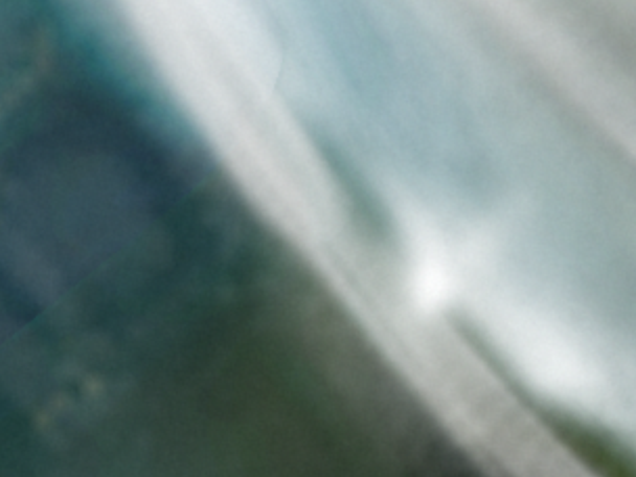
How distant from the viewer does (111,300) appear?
0.356ft

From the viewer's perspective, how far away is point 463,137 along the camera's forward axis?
6.5 cm

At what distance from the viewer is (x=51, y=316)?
10.8 centimetres

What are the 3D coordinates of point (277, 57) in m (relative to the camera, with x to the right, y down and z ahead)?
(-0.003, -0.015, 0.099)

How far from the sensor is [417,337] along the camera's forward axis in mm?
107

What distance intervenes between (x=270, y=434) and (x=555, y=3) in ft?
0.23

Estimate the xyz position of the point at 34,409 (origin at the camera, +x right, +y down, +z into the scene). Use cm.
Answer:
(-2.5, 1.5, 10.9)

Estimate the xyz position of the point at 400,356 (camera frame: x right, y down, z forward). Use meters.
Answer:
(0.007, 0.010, 0.108)

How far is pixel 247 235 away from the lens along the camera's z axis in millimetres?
109

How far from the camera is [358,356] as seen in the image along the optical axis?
11.0 centimetres

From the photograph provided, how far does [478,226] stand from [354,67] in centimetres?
1.3

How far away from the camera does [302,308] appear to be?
0.361 feet

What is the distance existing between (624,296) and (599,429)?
0.04 m

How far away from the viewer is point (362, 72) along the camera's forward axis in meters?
0.08

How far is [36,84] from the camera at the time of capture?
0.338 feet

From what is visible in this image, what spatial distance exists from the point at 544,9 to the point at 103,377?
70 millimetres
